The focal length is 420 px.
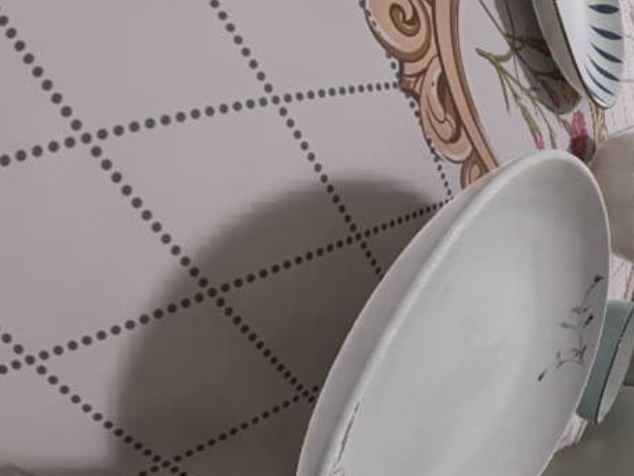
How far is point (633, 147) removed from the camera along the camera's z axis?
0.840 ft

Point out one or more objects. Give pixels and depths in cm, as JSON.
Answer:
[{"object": "white plate", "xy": [413, 413], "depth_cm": 15.0}]

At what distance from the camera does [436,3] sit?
6.95 inches

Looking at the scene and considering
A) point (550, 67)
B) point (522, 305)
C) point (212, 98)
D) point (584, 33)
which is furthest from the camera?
point (584, 33)

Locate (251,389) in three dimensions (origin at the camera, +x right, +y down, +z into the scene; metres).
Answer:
(-0.024, 0.057, 0.152)

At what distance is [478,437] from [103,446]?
175 mm

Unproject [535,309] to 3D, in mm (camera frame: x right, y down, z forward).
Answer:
(112, 36, 197)

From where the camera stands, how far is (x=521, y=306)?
0.19 metres

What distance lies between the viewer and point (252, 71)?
132mm

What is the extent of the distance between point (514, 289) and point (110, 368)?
0.547 ft

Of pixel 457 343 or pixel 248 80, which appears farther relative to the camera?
pixel 457 343

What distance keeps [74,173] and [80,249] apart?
0.02m

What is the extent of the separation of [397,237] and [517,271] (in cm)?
5.7

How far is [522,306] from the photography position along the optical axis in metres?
0.19

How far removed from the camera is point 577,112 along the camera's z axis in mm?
293

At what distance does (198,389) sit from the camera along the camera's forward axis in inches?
5.43

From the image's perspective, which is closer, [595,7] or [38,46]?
[38,46]

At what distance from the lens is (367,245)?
0.570ft
